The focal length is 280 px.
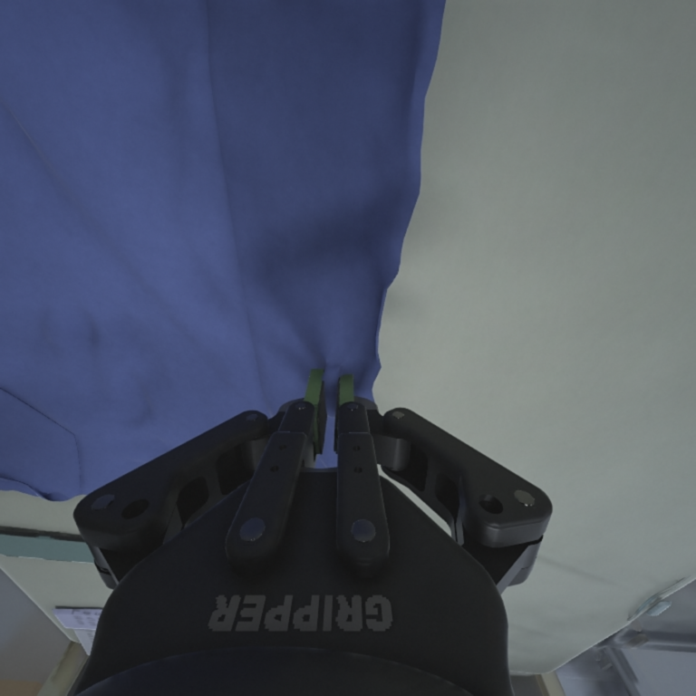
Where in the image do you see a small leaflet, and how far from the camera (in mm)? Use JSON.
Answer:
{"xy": [84, 617], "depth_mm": 547}

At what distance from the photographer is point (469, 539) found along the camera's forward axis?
74mm

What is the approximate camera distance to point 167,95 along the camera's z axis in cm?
16.1

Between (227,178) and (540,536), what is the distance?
21.3 cm

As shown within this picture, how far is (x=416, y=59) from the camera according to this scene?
91 millimetres

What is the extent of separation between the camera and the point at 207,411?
0.28 meters

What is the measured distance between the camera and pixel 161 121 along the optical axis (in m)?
0.17

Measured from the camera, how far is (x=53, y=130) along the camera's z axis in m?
0.17

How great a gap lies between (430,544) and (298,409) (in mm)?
67

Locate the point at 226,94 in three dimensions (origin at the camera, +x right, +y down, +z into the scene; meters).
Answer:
(-0.063, -0.130, 0.143)

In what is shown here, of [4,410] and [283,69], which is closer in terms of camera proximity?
[283,69]

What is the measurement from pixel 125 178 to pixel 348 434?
0.22 meters

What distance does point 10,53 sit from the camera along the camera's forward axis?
6.13 inches

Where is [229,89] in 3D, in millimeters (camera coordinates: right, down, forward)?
(-60, -131, 141)

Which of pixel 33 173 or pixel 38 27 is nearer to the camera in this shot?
pixel 38 27

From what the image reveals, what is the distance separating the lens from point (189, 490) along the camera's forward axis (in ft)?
0.34

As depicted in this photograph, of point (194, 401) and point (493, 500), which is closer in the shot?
point (493, 500)

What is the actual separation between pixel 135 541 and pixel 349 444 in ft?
0.20
